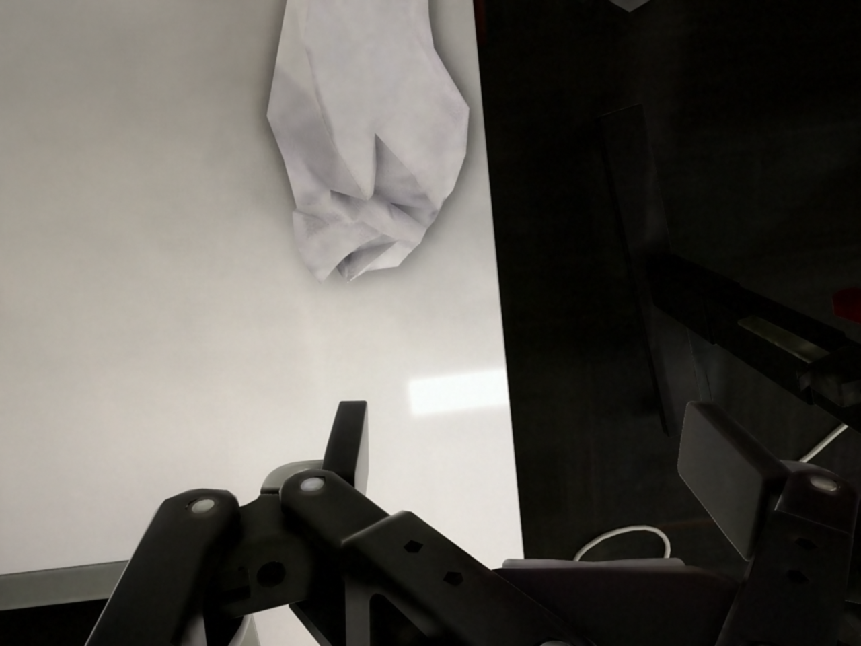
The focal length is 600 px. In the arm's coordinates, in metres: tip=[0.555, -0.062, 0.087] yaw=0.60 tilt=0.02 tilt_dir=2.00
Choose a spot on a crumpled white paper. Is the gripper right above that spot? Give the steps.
Crumpled white paper: at (356, 207)
Spot straight below the gripper: (486, 329)
Error right in the picture ≈ -0.050 m
Error up in the picture ≈ 0.052 m
Picture right, in the arm's axes = (cos(yaw), sin(yaw)) = (cos(0.60), sin(0.60)) = (0.825, 0.565)
Picture up, in the arm's axes = (-sin(yaw), cos(yaw)) = (-0.565, 0.825)
Move = error right × picture right + error up × picture up = -0.050 × (0.825, 0.565) + 0.052 × (-0.565, 0.825) = (-0.071, 0.015) m
New position = tip + move = (0.555, -0.062) + (-0.071, 0.015) = (0.484, -0.047) m
Length of the move = √((-0.071)² + 0.015²) = 0.073 m
Lined up (within 0.02 m)? 0.073 ≥ 0.02, so no
